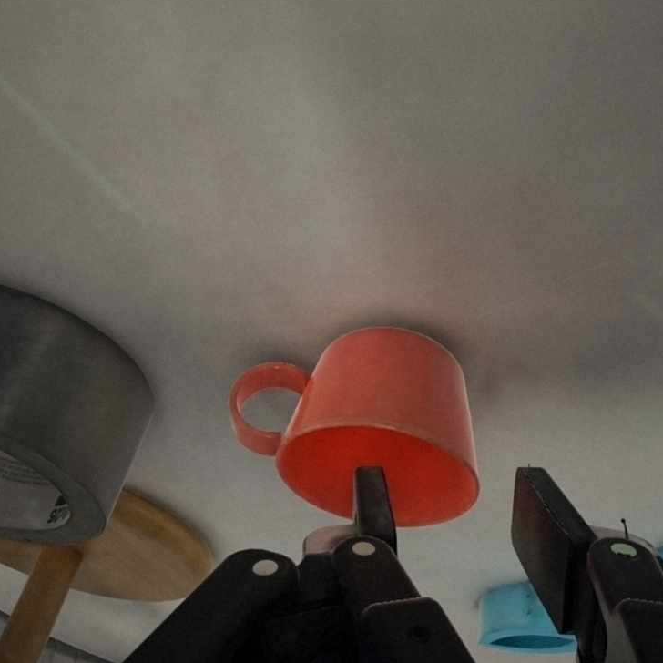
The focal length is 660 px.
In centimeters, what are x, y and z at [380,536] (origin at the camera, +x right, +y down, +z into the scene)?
(1.0, 4.1, 13.1)

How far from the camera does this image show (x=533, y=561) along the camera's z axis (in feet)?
0.49

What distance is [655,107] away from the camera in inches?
5.32

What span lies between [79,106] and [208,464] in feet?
0.57

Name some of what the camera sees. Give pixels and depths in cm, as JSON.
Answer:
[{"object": "orange cup", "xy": [358, 387], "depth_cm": 17.6}]

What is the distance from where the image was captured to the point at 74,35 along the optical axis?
146 mm

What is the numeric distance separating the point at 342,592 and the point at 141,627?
19.11 inches

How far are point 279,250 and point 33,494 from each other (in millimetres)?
159

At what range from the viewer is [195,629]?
3.89 inches

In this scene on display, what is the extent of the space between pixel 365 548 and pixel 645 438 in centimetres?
14.1

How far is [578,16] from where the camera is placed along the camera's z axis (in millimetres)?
125

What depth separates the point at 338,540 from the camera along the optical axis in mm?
134

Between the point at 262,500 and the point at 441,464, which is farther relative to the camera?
the point at 262,500

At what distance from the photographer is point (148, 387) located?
0.25m

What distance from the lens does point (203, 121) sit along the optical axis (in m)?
0.16

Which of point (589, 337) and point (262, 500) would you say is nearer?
point (589, 337)

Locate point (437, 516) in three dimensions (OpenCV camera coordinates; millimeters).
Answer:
(32, 57, 200)

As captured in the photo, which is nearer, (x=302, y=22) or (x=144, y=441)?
(x=302, y=22)
